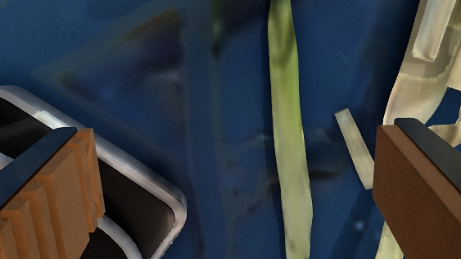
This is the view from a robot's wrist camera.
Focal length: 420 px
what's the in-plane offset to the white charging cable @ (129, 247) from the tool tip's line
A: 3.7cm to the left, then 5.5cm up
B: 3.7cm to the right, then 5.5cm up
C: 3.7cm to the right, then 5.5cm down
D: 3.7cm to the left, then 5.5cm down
D
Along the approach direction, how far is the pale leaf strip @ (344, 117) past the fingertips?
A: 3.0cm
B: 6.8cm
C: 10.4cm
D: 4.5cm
B
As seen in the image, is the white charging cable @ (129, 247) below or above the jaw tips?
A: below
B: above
A
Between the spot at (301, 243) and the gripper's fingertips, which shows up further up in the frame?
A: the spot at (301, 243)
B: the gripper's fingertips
B
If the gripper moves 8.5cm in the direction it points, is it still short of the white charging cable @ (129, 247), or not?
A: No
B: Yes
A
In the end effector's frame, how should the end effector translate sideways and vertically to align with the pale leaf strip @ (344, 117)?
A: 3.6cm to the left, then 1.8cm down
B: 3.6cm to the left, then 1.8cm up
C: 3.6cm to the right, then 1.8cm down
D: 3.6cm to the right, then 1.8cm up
C
